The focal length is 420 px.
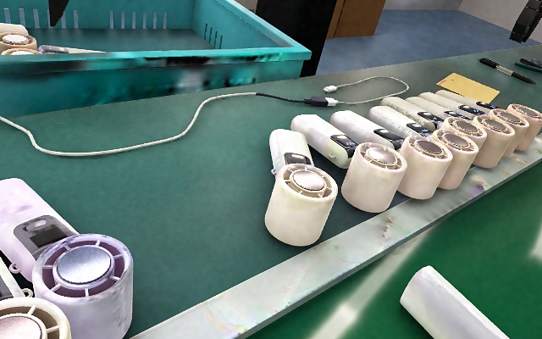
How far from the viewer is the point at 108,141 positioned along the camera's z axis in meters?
0.443

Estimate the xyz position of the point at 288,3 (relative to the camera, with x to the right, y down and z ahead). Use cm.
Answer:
(4.7, -44.6, 111.9)

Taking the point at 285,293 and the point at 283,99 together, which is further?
the point at 283,99

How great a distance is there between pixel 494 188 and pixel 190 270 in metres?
0.433

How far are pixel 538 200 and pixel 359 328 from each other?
377 mm

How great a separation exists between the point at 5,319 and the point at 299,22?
3.433 feet

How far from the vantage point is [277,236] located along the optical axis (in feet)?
1.220

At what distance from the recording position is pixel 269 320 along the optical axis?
12.35 inches

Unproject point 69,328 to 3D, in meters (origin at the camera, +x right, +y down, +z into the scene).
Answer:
(-0.104, 0.082, 0.214)

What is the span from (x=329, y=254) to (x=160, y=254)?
149 mm

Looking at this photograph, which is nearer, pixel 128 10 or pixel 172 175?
pixel 172 175

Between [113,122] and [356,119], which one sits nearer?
[113,122]

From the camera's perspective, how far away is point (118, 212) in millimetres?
364

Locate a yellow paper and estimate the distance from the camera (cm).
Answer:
(459, 84), 85.0 cm

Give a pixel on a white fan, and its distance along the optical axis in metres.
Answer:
[440, 301], 0.318 metres

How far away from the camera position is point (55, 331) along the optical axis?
0.226 m

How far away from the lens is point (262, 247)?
36.7cm

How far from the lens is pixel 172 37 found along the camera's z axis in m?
0.931

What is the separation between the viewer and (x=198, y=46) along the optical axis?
0.924 m
